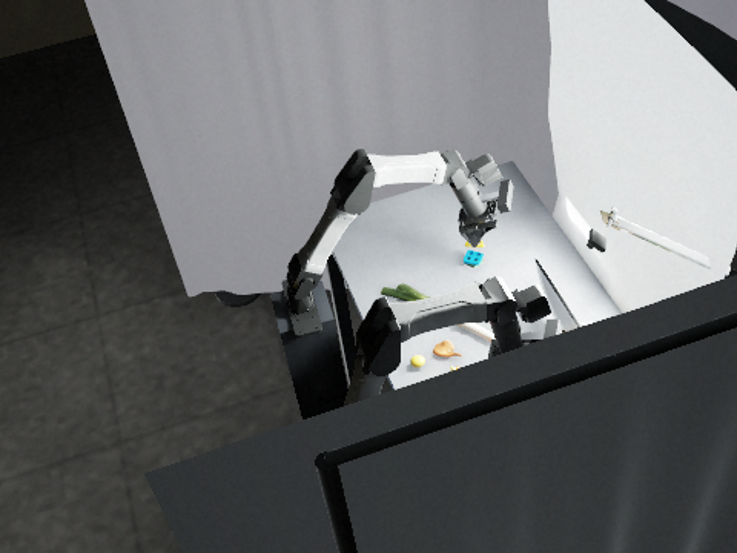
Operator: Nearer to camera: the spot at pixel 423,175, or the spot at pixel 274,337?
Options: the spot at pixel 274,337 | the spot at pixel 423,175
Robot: the spot at pixel 423,175
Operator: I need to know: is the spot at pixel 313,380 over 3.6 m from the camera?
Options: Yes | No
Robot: No
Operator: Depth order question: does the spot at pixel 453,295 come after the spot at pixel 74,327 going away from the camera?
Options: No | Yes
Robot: No
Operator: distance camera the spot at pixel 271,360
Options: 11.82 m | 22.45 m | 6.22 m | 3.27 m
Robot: 3.27 m
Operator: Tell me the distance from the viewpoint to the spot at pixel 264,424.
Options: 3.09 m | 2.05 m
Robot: 3.09 m
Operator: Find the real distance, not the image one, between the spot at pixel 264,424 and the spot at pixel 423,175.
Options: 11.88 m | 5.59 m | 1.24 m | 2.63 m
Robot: 1.24 m
